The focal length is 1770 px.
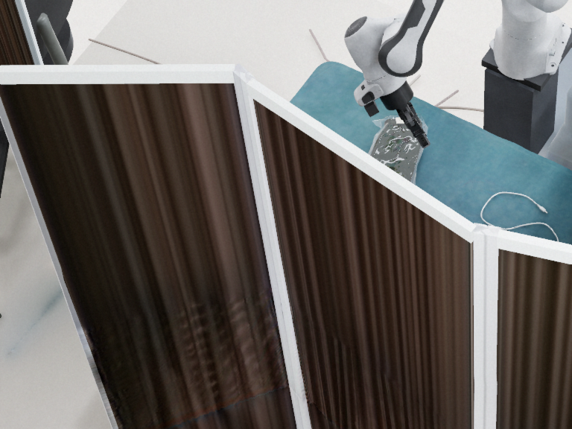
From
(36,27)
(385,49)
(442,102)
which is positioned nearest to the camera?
(385,49)

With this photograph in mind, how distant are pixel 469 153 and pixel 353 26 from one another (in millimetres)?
493

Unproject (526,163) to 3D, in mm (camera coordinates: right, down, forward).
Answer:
(588, -125, 4341)

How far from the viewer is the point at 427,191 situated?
4.318 meters

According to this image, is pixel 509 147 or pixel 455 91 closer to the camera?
pixel 509 147

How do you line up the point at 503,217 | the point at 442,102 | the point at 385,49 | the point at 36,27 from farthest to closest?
the point at 442,102 > the point at 36,27 > the point at 503,217 > the point at 385,49

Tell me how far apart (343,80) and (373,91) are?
1.322 feet

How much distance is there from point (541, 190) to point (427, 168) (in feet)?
0.935

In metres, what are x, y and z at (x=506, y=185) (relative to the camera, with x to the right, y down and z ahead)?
(0.537, -0.070, 4.309)

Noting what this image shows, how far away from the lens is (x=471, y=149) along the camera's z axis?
14.363ft

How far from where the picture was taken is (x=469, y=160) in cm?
435.9

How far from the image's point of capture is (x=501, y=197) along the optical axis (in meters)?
4.291

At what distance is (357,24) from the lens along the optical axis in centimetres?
409.9

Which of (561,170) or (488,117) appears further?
(488,117)

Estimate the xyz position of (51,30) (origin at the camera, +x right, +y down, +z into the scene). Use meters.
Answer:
(-0.617, -0.482, 4.651)

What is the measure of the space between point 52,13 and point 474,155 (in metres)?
1.205

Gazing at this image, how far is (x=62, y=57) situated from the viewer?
4.730 metres

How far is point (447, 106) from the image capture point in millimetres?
5280

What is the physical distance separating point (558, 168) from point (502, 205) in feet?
0.575

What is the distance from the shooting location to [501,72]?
448.1cm

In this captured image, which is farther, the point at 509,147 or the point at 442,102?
the point at 442,102

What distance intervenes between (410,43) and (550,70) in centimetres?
62.4

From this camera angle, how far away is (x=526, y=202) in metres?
4.277
